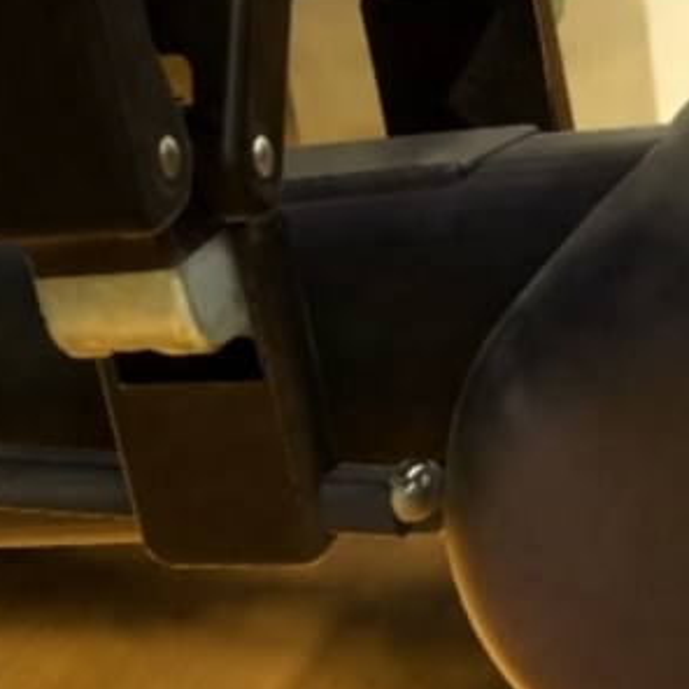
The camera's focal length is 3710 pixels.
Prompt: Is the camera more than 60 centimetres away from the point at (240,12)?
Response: no

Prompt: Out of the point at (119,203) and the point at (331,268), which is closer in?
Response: point at (119,203)

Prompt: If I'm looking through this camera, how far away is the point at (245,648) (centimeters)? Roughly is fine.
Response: 42

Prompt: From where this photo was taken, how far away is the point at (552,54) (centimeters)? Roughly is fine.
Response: 44

